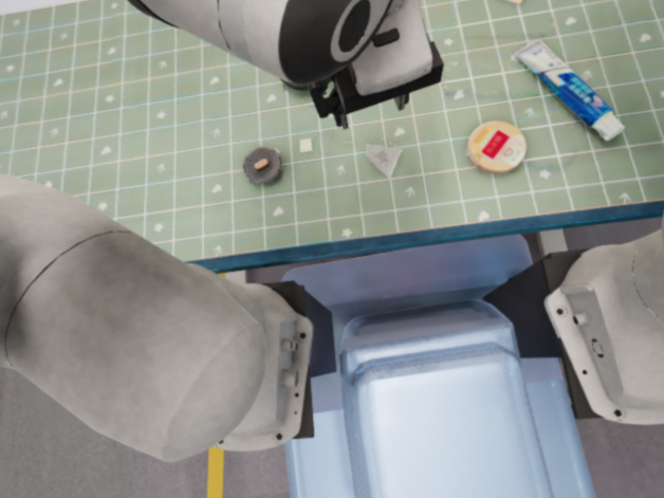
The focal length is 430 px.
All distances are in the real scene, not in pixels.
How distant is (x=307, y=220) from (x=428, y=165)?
7.87 inches

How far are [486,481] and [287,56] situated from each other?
503mm

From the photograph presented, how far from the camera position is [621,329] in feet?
1.517

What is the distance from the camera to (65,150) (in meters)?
0.728

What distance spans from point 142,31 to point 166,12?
59.1cm

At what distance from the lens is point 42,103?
760 millimetres

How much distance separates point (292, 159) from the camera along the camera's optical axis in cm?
66.9

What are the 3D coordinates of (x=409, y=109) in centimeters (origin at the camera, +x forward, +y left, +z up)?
(66.5, -12.1, 21.8)

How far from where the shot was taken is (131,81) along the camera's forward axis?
0.747 meters

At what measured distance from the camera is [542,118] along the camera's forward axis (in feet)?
2.079

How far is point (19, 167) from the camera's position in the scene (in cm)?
73.1

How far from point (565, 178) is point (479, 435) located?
1.220 ft

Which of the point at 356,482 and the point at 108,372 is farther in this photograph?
the point at 356,482

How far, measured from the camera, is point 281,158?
2.205 ft

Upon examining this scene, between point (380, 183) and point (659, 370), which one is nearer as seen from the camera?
point (659, 370)

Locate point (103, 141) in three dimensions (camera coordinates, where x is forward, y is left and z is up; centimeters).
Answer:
(72.3, 38.9, 18.3)

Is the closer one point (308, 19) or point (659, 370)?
point (308, 19)
